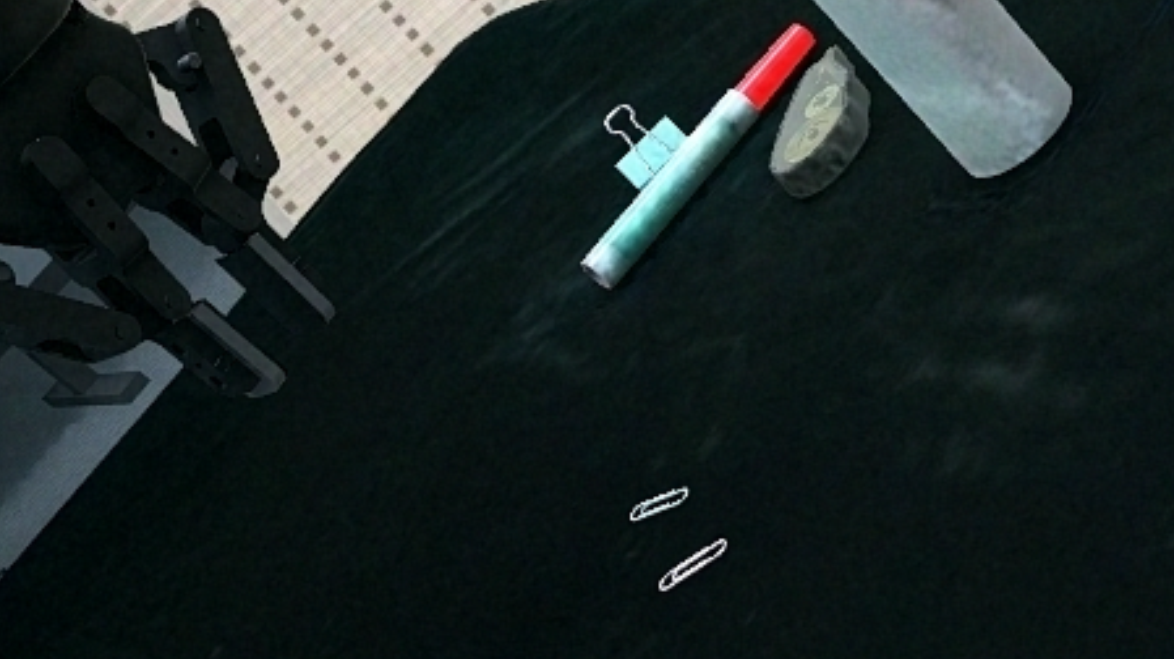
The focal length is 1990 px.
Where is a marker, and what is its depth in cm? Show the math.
Pixel: (699, 160)
Edges: (593, 279), (747, 99)
Size in the image = √((747 - 593)² + (279 - 99)²) = 237 px
Physical size ≈ 10.3 cm
Distance = focal length × physical size / size in the image = 1990 × 10.3 / 237 = 86.5 cm
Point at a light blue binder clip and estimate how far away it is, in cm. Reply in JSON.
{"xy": [649, 163], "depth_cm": 90.6}
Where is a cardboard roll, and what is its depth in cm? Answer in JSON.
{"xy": [926, 61], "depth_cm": 65.6}
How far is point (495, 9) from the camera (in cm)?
172.5
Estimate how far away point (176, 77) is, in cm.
63.8
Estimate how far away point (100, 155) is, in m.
0.609
